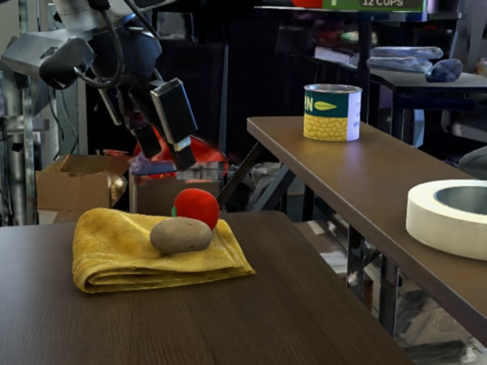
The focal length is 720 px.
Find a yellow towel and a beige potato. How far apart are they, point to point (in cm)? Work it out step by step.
Yellow towel: at (120, 236), depth ≈ 78.4 cm
Beige potato: at (163, 239), depth ≈ 73.8 cm
Difference across the image ≈ 5.6 cm
Depth difference = 78.4 - 73.8 = 4.6 cm
Total distance = √(difference across the image² + depth difference²) = √(5.6² + 4.6²) = 7.2 cm
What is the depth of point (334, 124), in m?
0.80
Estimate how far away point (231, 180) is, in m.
0.96
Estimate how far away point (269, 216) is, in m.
0.95
